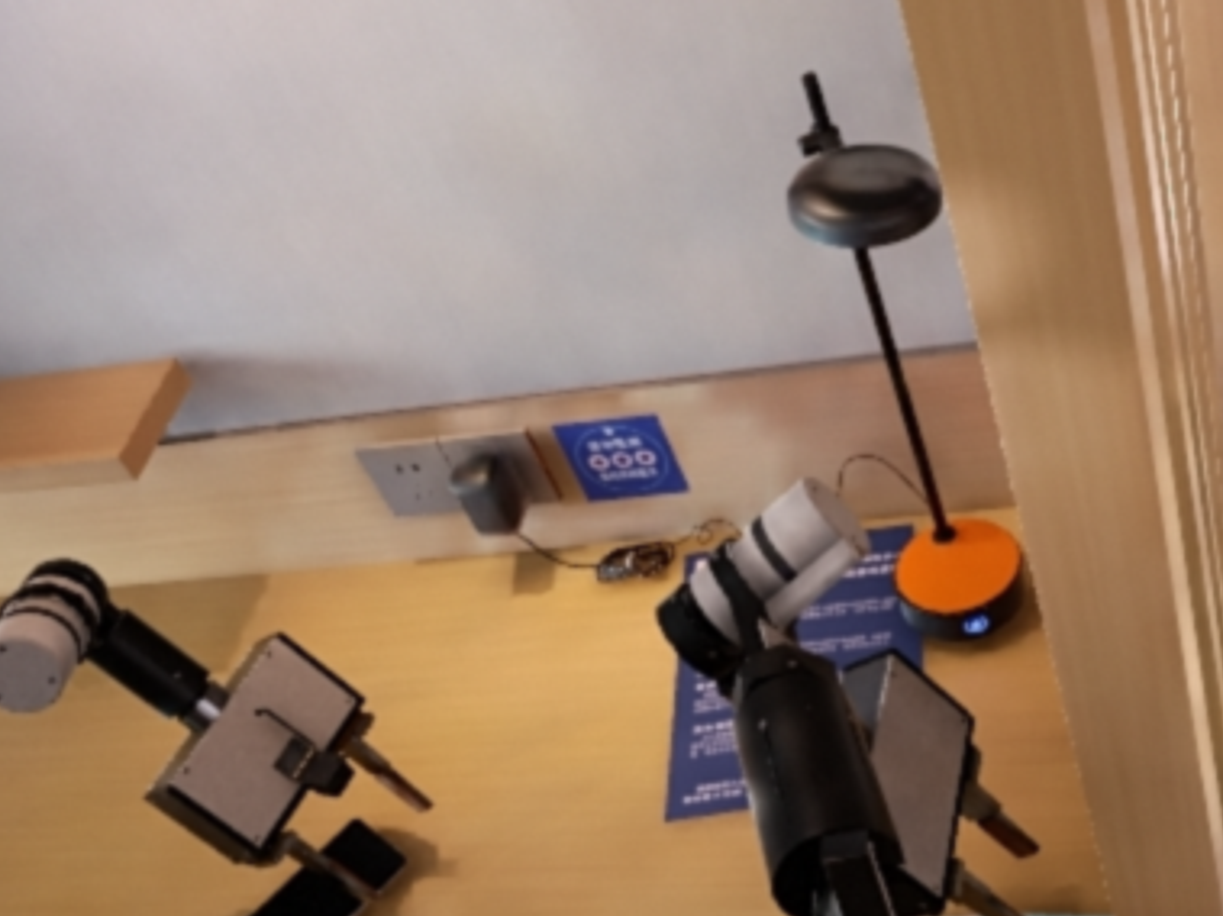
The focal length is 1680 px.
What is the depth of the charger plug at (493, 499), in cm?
143.3
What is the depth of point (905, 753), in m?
1.01
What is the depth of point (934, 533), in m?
1.36
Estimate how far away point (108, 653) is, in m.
1.14
